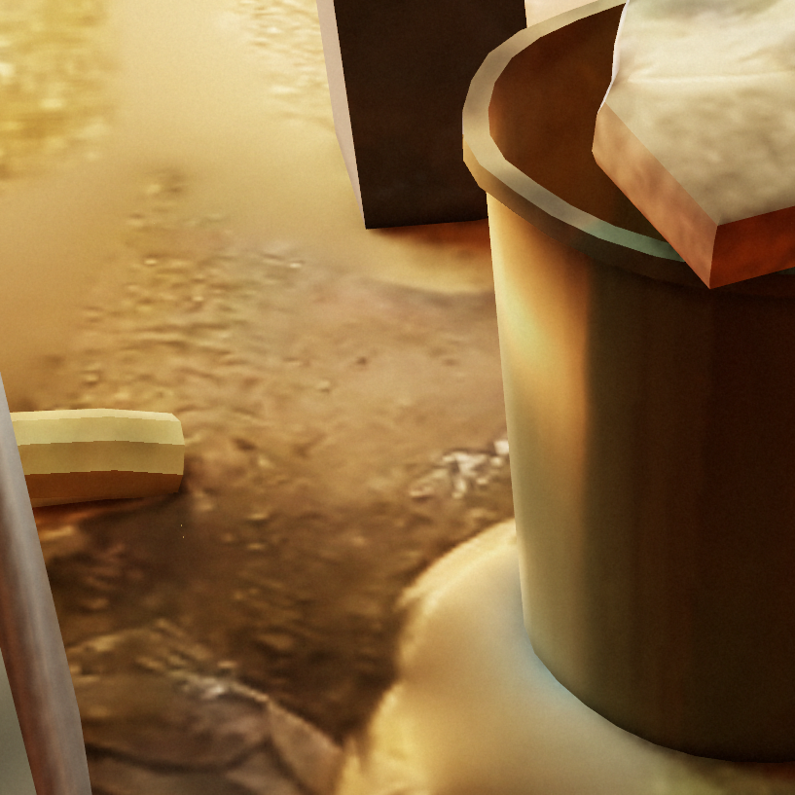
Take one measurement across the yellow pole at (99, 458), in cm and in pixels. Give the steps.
Physical span: about 5.0 cm
Endpoints: (95, 408), (103, 499)
Apparent span = sqrt((103 - 95)^2 + (499 - 408)^2) = 91 px
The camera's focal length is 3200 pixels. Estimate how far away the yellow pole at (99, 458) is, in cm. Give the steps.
Distance from the camera = focal length * physical span / apparent span = 3200 * 5.0 / 91 = 175.8 cm
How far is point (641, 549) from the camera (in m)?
1.550
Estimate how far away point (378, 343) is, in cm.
188.1
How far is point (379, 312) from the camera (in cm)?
190.5
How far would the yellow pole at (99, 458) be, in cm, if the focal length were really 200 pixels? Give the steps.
Distance from the camera = focal length * physical span / apparent span = 200 * 5.0 / 91 = 11.0 cm
